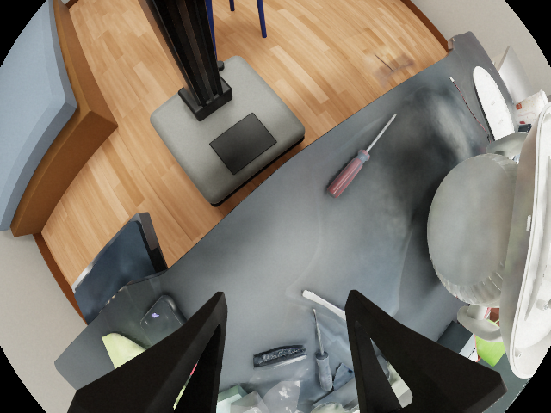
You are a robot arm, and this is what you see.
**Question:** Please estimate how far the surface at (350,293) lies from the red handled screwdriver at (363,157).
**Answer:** approximately 15.8 cm

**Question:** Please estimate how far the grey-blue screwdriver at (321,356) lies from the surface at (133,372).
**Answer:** approximately 24.3 cm

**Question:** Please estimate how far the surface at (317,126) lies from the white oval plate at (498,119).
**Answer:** approximately 79.1 cm

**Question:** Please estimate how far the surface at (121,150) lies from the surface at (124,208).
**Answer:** approximately 29.6 cm

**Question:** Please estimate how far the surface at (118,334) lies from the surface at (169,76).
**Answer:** approximately 113.5 cm

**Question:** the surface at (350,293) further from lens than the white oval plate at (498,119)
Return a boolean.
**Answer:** false

